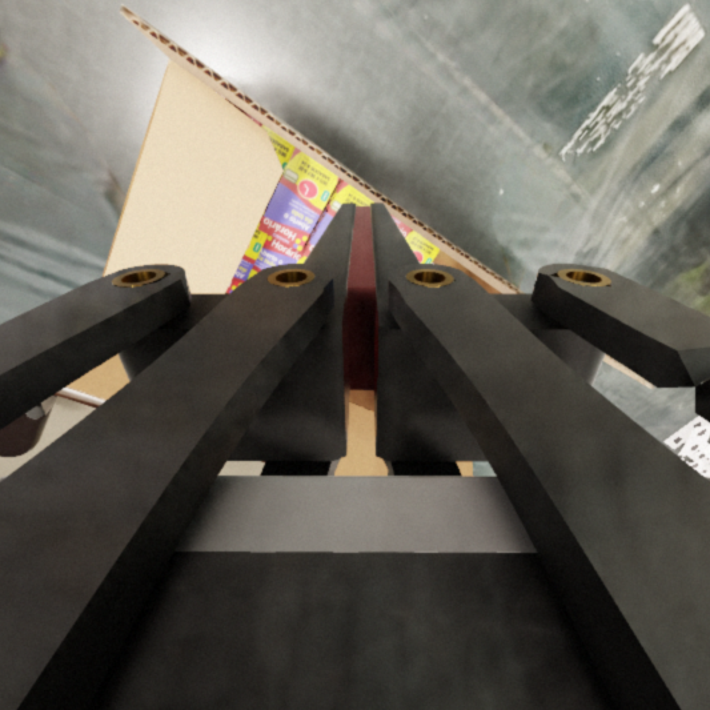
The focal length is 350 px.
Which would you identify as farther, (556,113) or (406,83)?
(556,113)

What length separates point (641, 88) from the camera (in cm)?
36.8

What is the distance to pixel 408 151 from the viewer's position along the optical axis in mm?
377

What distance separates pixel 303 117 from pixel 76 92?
209mm

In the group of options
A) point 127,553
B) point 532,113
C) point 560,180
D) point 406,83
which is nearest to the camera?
point 127,553

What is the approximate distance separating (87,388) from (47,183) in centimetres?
25.5

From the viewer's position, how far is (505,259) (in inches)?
18.38

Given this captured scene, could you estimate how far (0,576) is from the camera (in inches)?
0.63

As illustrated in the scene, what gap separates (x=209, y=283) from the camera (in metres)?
0.292

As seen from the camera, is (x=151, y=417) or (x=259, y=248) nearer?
(x=151, y=417)

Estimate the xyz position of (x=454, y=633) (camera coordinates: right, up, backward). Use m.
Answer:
(0.005, -0.013, -0.018)

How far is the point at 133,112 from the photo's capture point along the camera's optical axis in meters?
0.330

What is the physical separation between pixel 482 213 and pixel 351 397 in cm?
28.3

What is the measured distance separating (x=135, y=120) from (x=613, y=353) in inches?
17.66

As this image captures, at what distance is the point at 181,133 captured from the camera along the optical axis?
0.766 ft

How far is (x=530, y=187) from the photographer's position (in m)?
0.416

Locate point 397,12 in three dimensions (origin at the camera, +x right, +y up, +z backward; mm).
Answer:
(41, 325, -309)

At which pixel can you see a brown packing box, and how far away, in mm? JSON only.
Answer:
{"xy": [228, 168], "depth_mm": 247}
